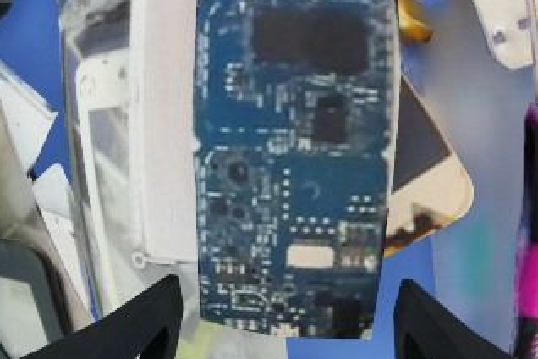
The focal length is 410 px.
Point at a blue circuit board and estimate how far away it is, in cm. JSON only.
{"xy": [268, 244], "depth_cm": 10.4}
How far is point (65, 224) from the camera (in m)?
0.14
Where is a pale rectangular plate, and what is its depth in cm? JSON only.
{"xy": [178, 246], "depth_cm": 10.9}
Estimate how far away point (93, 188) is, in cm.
11.9
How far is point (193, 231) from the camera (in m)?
0.11
